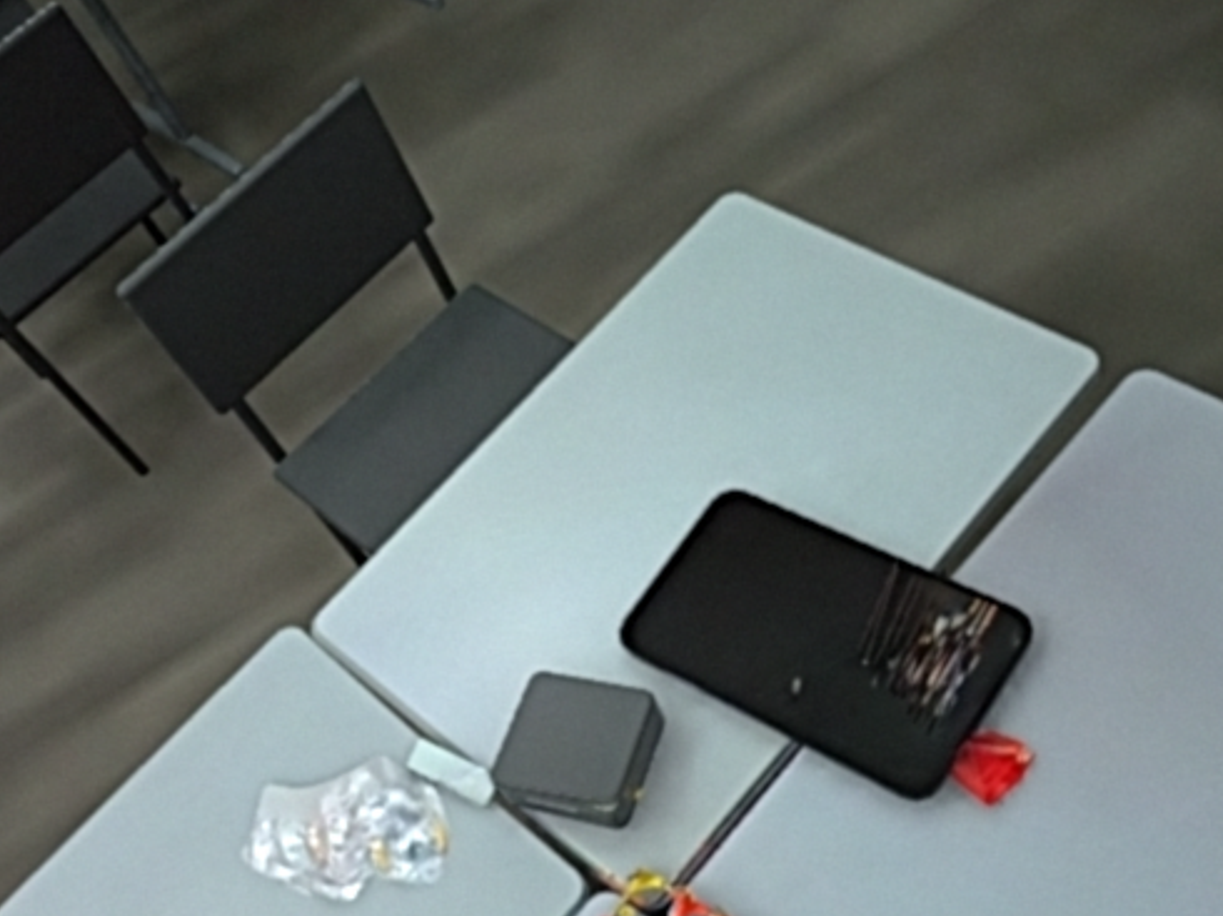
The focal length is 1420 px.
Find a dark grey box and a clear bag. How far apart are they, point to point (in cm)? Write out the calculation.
Dark grey box: at (610, 735), depth ≈ 124.0 cm
Clear bag: at (290, 827), depth ≈ 133.2 cm
Offset across the image ≈ 31.7 cm
Depth offset = 133.2 − 124.0 = 9.2 cm
Total distance = √(offset across the image² + depth offset²) = √(31.7² + 9.2²) = 33.0 cm
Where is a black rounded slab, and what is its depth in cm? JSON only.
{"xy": [747, 622], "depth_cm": 130.7}
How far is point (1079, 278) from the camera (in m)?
2.206
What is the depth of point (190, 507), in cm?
246.7
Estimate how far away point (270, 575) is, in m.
2.340
